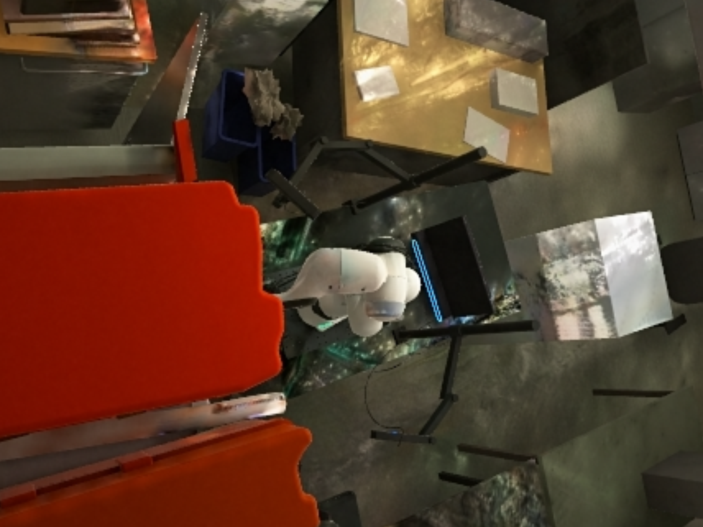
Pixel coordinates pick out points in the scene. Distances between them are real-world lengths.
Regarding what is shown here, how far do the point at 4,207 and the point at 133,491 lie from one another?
43.0 centimetres

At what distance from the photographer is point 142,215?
907mm

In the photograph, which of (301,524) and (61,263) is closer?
(61,263)

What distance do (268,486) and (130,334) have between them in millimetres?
325

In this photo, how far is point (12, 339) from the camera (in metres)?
0.795

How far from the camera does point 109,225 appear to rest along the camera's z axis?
0.881 metres

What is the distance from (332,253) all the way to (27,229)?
2.297 ft

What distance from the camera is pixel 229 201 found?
3.225ft

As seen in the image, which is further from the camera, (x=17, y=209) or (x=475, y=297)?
(x=475, y=297)

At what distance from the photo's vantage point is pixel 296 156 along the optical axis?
3.136m

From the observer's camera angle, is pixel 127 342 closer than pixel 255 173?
Yes

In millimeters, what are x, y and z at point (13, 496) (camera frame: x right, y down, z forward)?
(-471, 326, 828)

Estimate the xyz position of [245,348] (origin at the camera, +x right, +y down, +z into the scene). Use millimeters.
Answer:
(-171, 139, 957)

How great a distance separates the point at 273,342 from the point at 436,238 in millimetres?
1433

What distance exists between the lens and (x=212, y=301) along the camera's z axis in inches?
37.08

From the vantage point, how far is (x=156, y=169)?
1.041 metres

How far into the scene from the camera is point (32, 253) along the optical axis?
82.3 cm
